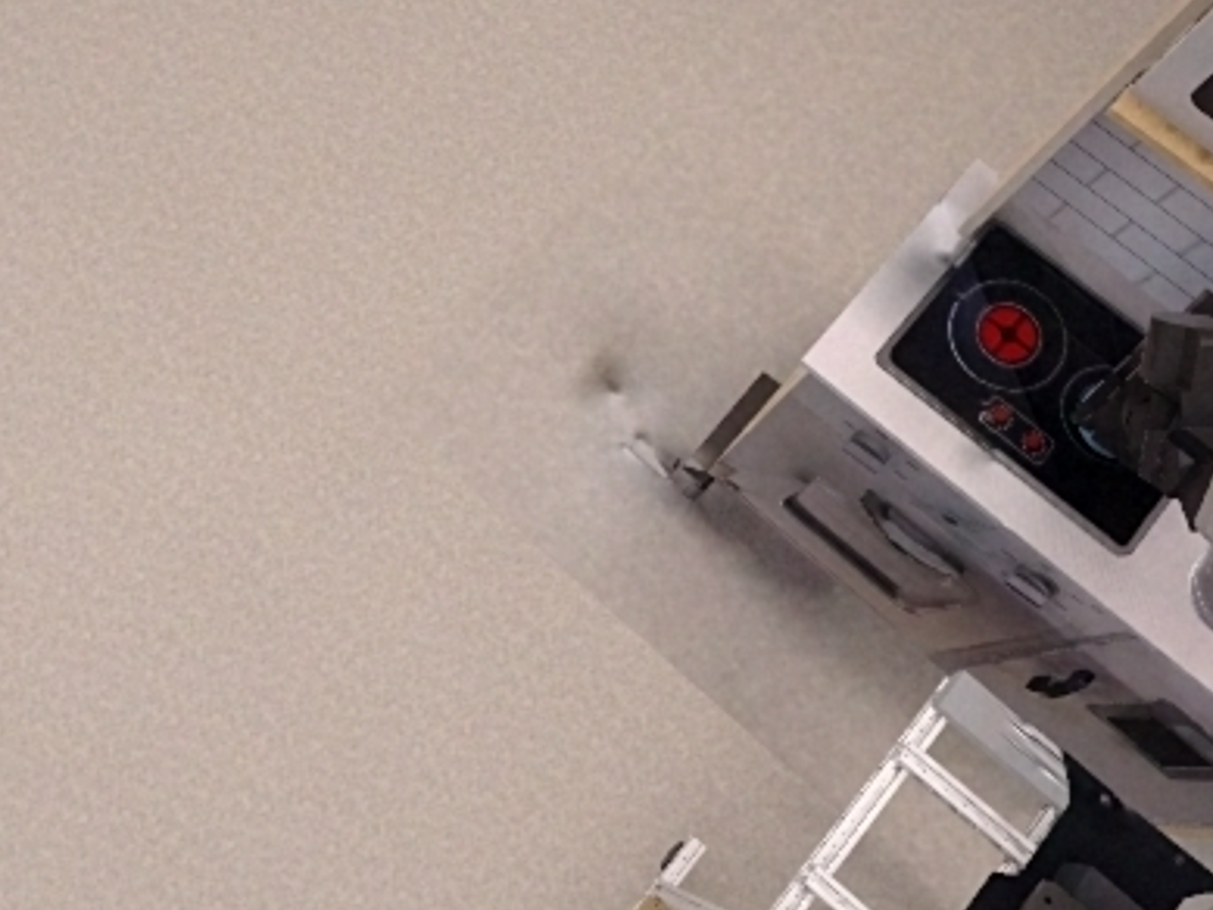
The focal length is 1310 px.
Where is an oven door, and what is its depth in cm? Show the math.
Pixel: (793, 475)
Opposite edges: (748, 433), (997, 638)
Apparent size = √((997 - 748)² + (638 - 433)²) = 323 px
True size ≈ 33.1 cm
Distance = focal length × true size / apparent size = 1310 × 33.1 / 323 = 134.2 cm
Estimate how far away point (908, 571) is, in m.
1.444
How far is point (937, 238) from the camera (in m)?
1.238
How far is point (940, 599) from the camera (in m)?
1.441
